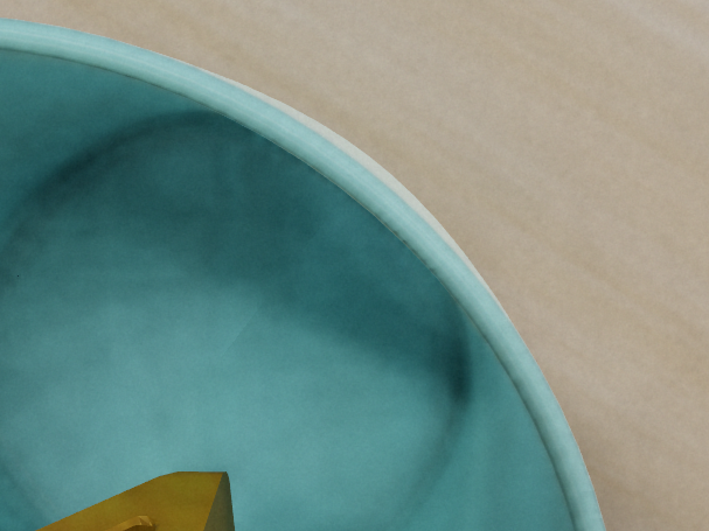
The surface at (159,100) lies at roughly 158 millimetres from the camera.
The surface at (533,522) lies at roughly 121 millimetres from the camera.
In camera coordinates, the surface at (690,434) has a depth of 186 millimetres.
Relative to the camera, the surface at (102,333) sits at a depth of 187 millimetres.
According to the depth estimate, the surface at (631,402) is 186 millimetres from the camera.
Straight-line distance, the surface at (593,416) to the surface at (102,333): 69 millimetres.
